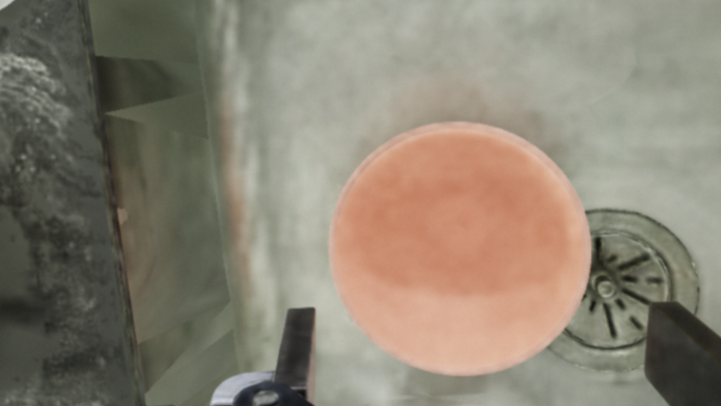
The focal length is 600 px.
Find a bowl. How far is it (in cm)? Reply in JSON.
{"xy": [433, 218], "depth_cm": 41.7}
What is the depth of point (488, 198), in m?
0.408
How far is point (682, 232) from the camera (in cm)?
40.0
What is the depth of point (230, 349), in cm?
41.8
